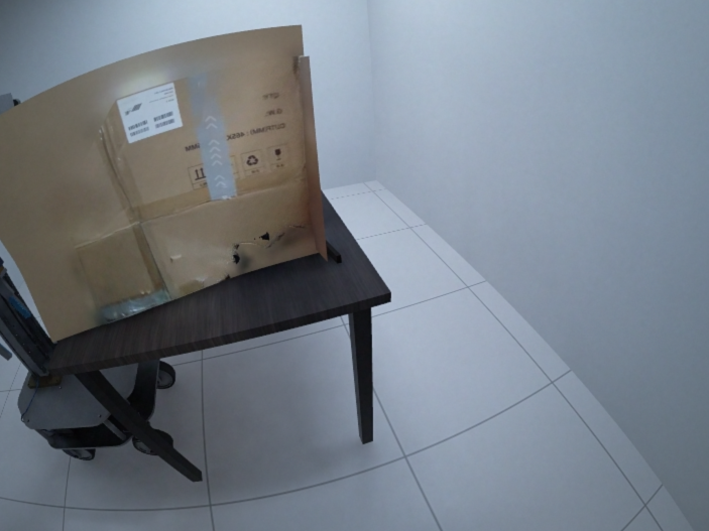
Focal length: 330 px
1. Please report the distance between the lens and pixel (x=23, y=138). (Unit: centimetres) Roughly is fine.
30
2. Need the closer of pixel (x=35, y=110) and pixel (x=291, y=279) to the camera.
pixel (x=35, y=110)
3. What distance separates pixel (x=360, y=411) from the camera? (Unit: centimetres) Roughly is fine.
90
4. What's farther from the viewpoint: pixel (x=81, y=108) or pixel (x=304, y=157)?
pixel (x=304, y=157)
